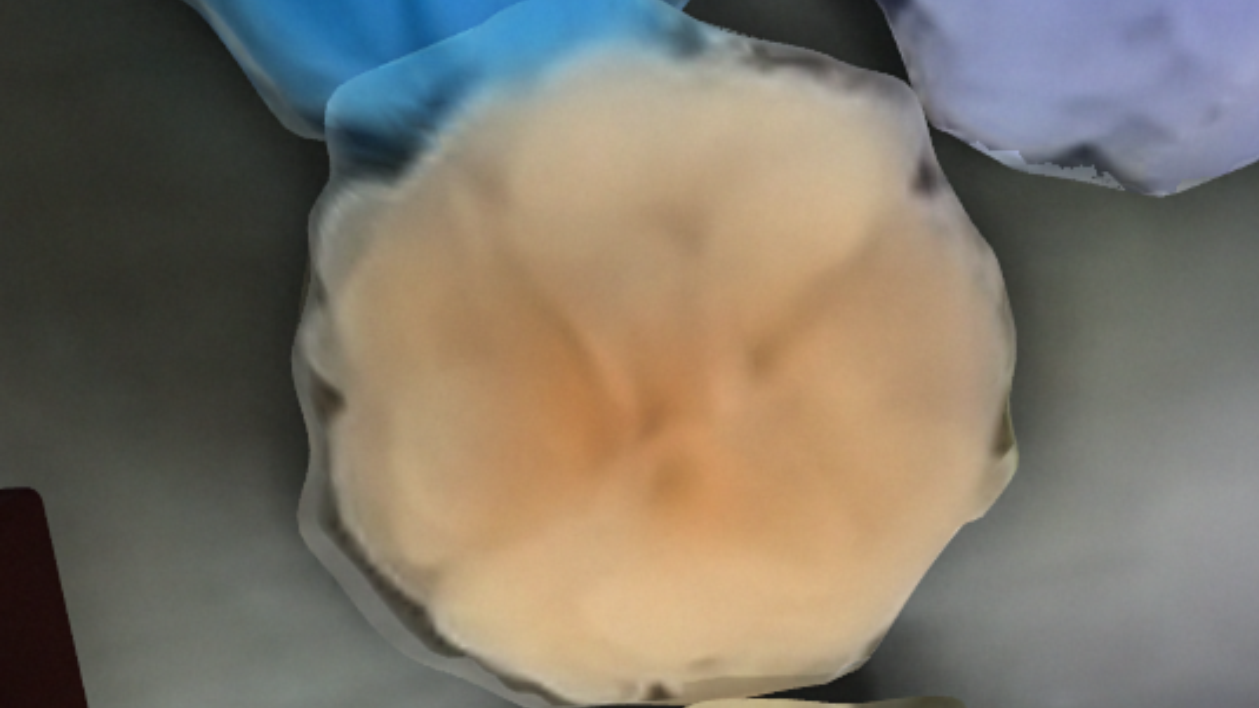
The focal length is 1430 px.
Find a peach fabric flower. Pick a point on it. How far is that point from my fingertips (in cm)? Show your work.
Where the fingertips would meet: pixel (722, 644), depth: about 7.7 cm
Peach fabric flower: pixel (655, 304), depth: about 9.2 cm
Ahead = object depth - fingertip depth = 9.2 - 7.7 = 1.5 cm
Right of the fingertips: about -0.5 cm
Down from the fingertips: about -2.1 cm
Total distance = sqrt(ahead^2 + right^2 + down^2) = sqrt(1.5^2 + (-0.5)^2 + (-2.1)^2) = 2.6 cm
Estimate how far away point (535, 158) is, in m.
0.090
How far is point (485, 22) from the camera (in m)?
0.090
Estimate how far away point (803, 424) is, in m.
0.096
